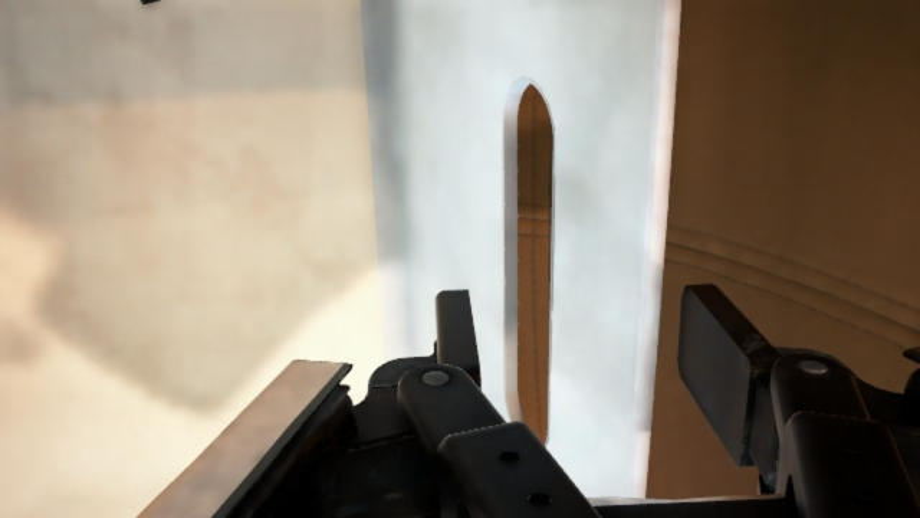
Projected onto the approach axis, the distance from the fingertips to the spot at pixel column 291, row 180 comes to 11cm.
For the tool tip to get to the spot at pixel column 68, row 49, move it 15cm to the left, 5cm up and 9cm forward.
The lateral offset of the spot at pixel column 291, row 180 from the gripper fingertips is 8cm to the left.
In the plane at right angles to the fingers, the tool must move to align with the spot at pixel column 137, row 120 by 13cm to the left and 3cm up.
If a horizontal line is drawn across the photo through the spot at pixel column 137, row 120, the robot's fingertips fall below it.
